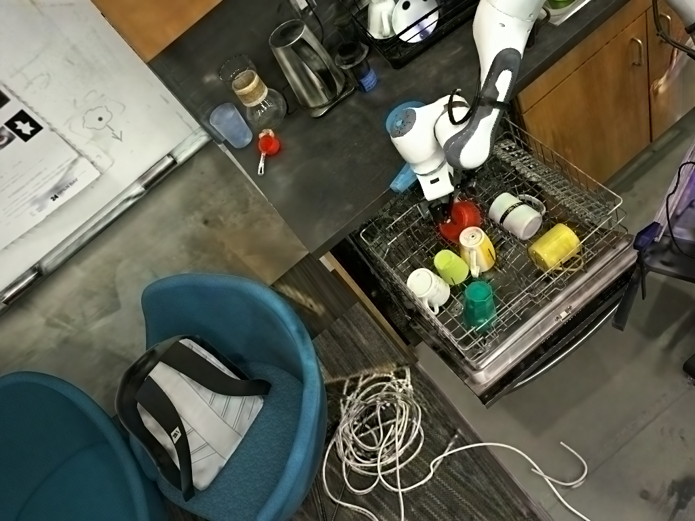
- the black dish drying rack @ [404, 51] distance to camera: 184 cm
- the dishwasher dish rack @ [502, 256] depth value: 171 cm
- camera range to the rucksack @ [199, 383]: 178 cm
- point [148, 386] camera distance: 169 cm
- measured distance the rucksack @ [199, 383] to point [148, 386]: 15 cm
